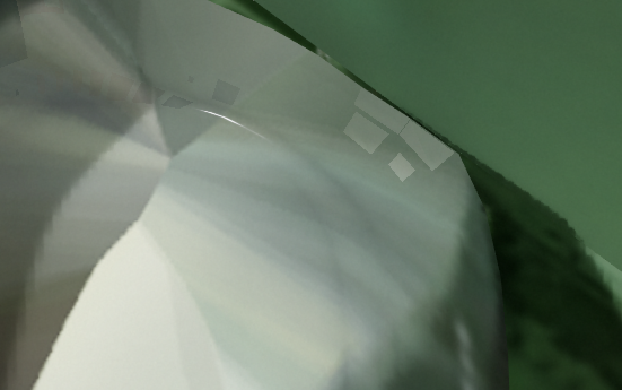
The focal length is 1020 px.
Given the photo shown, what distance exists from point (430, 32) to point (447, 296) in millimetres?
71

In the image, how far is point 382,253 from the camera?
0.241 m

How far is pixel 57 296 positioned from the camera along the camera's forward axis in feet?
0.809

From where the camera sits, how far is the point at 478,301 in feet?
0.635

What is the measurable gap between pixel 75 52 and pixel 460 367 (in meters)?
0.134

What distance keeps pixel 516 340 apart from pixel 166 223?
91 millimetres

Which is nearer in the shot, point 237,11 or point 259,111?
point 259,111

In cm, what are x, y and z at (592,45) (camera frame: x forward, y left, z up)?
(20.8, -5.7, 3.0)

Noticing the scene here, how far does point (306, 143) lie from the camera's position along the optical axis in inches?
10.45

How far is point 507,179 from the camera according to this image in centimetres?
26.3

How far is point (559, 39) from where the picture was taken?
214 millimetres

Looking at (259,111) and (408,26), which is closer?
(408,26)

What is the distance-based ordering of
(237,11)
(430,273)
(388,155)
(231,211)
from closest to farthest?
1. (430,273)
2. (388,155)
3. (231,211)
4. (237,11)

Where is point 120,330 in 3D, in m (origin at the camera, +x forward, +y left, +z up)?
(0.242, 0.045, -0.032)

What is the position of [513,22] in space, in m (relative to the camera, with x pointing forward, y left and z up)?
(0.221, -0.044, 0.037)

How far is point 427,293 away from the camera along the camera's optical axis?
21.6 centimetres

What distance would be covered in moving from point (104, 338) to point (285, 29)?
10.5cm

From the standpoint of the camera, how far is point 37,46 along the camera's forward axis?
0.259 meters

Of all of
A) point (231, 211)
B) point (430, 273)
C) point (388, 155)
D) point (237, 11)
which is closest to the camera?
point (430, 273)

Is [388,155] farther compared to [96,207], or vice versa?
[96,207]

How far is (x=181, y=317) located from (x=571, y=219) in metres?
0.099

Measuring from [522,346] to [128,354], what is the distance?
0.306 feet

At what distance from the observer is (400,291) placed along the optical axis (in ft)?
0.750
